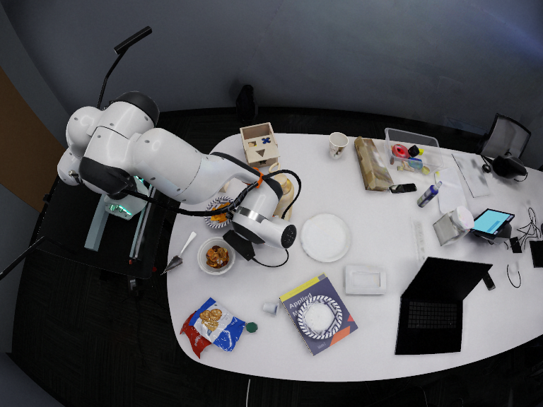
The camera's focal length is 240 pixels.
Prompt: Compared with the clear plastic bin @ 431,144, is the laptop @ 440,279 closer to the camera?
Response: Yes

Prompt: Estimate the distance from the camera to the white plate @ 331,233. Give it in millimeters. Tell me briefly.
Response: 924 mm, roughly.

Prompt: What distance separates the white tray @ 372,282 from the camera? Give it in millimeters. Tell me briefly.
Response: Somewhere near 809 mm.

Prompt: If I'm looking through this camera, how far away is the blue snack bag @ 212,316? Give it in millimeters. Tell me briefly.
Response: Somewhere near 750 mm.

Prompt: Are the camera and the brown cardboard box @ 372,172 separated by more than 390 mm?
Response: Yes

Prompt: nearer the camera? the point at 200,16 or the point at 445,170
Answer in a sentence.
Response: The point at 445,170 sits closer.

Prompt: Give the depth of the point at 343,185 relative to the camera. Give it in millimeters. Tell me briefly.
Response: Close to 1027 mm.

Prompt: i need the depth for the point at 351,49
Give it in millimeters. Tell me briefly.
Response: Looks like 1613 mm.

